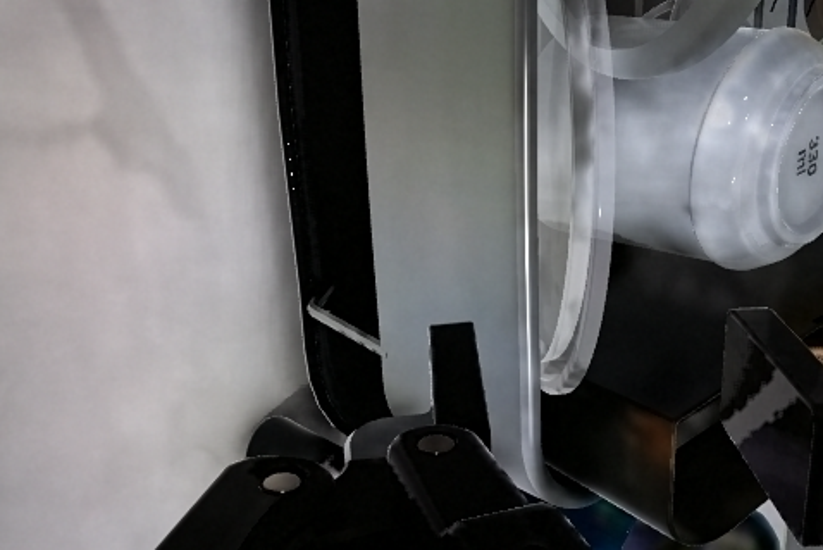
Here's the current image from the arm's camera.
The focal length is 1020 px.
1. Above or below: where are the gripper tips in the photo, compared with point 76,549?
above
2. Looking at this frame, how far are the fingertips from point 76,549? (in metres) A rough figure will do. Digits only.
0.24
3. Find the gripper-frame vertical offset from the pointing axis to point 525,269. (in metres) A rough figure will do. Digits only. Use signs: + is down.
0.02
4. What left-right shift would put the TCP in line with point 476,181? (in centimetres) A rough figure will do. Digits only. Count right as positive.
-1
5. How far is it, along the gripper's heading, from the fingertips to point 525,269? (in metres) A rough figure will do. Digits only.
0.10
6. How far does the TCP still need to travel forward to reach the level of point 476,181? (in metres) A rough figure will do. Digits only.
0.11
